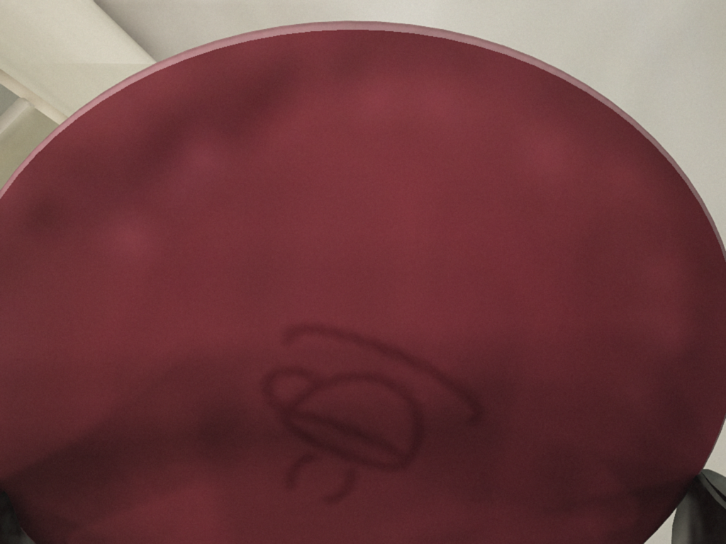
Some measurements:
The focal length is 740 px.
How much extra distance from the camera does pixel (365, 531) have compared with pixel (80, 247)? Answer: around 0.8 in
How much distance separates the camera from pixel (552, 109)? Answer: around 2.8 in
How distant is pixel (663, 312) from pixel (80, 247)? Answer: around 2.5 in
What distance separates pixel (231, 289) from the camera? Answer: around 3.1 in
